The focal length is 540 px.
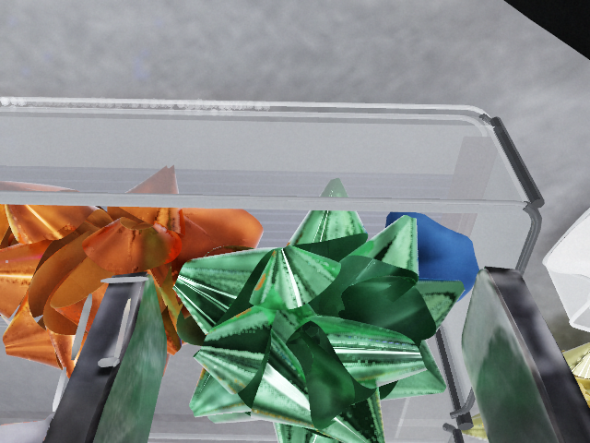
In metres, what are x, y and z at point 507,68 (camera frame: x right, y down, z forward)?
(0.047, -0.034, 0.119)

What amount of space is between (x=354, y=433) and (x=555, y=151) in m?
0.08

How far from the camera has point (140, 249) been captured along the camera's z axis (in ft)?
0.36

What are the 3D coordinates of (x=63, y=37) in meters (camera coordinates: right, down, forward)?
(-0.050, -0.040, 0.117)

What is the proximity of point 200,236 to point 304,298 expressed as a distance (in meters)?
0.03

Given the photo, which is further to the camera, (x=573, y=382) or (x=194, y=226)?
(x=194, y=226)

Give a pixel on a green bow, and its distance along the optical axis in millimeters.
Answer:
[323,319], 120 millimeters

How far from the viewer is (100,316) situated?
0.08m

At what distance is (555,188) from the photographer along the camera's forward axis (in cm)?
14.2

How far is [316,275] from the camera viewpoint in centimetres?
10.8

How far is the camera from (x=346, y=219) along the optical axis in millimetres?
111

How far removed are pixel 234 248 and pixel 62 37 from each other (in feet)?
0.20

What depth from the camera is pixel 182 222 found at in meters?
0.12

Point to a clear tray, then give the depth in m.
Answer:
(150, 169), 0.108 m

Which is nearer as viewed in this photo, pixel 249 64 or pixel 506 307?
pixel 506 307

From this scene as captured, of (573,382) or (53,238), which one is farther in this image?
(53,238)

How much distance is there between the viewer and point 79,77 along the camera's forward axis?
0.12 meters

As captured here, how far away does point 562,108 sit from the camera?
0.13 metres

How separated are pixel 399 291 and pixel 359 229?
0.075 feet
